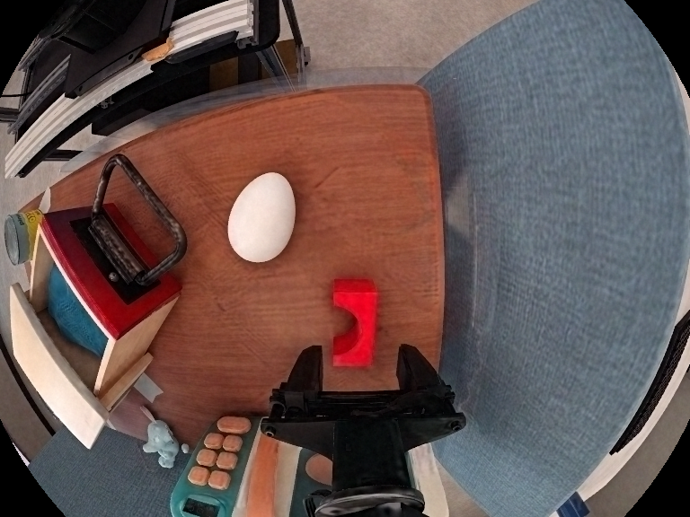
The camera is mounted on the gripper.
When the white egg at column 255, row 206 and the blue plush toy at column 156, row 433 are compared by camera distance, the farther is the blue plush toy.
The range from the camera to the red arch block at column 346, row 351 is 180 mm.
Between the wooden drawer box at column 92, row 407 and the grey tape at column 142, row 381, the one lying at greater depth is the grey tape.
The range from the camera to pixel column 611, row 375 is 101 mm.
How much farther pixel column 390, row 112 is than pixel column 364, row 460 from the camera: 86 mm.
